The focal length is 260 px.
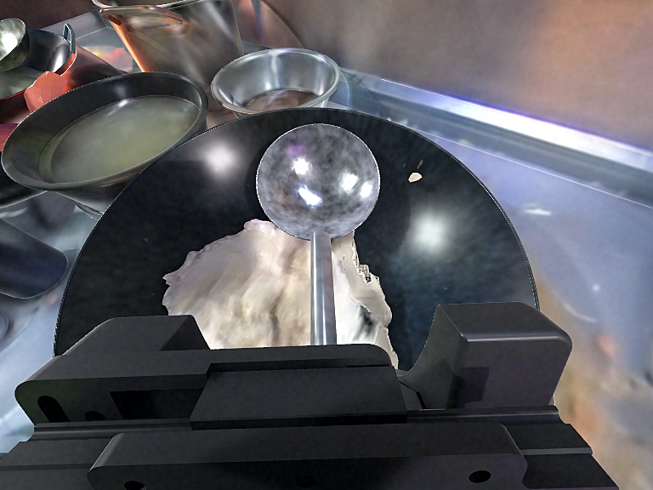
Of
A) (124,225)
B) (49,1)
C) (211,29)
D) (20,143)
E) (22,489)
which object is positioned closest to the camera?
(22,489)

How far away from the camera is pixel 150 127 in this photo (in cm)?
41.8

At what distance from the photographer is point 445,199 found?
10.38 inches

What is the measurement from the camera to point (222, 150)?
289 millimetres

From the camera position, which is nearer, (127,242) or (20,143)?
(127,242)

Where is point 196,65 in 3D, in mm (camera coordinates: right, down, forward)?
(-235, -324, 465)

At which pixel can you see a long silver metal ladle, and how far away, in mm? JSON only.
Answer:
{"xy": [317, 172], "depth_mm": 297}

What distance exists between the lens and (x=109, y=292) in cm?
22.3

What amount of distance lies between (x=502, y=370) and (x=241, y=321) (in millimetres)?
239

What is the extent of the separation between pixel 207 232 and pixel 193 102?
0.298 m

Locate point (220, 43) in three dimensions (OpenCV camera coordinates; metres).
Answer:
(-0.192, -0.365, 0.466)

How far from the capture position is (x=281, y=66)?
1.639 ft

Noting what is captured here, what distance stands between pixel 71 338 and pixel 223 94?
1.318ft

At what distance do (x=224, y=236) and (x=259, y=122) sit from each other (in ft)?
0.442

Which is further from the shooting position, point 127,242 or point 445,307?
point 127,242

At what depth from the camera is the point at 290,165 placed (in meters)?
0.288

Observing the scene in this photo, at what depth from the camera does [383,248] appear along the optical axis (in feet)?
0.971

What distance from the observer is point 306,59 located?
482 millimetres
